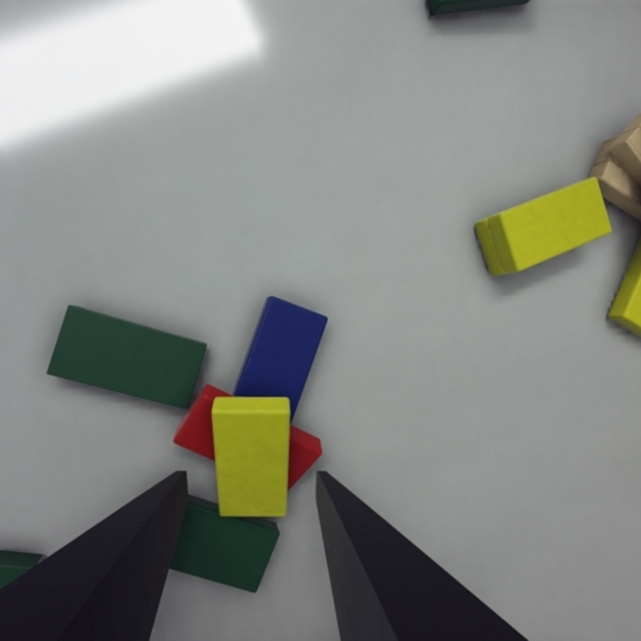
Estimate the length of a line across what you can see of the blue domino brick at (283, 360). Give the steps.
Physical size ≈ 2.2 cm
Endpoints: (248, 347), (310, 370)
Size in pixels = √((310 - 248)² + (370 - 347)²) = 66 px
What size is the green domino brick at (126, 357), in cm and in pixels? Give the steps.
Physical size ≈ 4.2 cm
Endpoints: (57, 338), (196, 378)
Size in pixels = √((196 - 57)² + (378 - 338)²) = 145 px
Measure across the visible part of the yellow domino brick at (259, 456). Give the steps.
Physical size ≈ 2.1 cm
Endpoints: (215, 456), (288, 456)
Size in pixels = 288 - 215 = 73 px
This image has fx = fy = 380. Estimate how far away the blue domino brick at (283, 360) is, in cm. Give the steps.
Distance = focal length × physical size / size in pixels = 380 × 2.2 / 66 = 12.7 cm
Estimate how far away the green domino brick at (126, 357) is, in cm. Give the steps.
Distance = focal length × physical size / size in pixels = 380 × 4.2 / 145 = 11.0 cm
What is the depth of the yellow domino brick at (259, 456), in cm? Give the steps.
Distance = focal length × physical size / size in pixels = 380 × 2.1 / 73 = 10.9 cm
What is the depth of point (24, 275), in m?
0.117
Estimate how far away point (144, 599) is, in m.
0.079
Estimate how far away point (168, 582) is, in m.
0.127
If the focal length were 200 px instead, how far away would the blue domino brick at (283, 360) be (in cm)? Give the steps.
Distance = focal length × physical size / size in pixels = 200 × 2.2 / 66 = 6.7 cm
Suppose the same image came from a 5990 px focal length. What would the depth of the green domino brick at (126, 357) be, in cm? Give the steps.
Distance = focal length × physical size / size in pixels = 5990 × 4.2 / 145 = 173.5 cm
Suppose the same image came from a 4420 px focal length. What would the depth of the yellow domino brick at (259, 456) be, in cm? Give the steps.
Distance = focal length × physical size / size in pixels = 4420 × 2.1 / 73 = 127.2 cm
